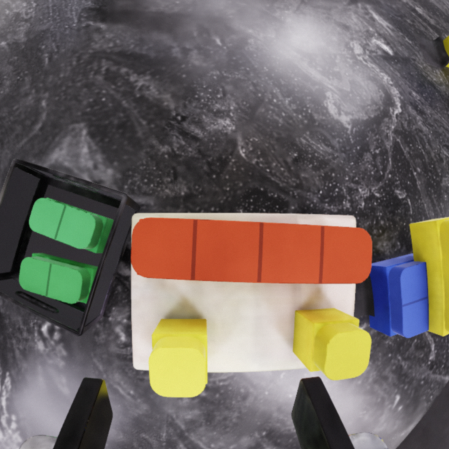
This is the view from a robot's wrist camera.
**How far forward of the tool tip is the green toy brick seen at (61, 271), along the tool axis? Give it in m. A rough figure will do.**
0.12m

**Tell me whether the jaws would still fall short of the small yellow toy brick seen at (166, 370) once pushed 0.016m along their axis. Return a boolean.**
true

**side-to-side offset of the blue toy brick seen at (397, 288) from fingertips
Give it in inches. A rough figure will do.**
right 6in

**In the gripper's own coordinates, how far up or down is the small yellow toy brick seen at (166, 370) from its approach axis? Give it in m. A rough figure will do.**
down 0.02m

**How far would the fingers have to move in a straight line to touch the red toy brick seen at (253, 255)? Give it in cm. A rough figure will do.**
7cm

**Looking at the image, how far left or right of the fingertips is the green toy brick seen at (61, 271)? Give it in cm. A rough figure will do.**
left 11cm

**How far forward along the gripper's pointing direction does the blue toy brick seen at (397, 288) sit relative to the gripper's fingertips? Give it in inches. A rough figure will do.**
4in

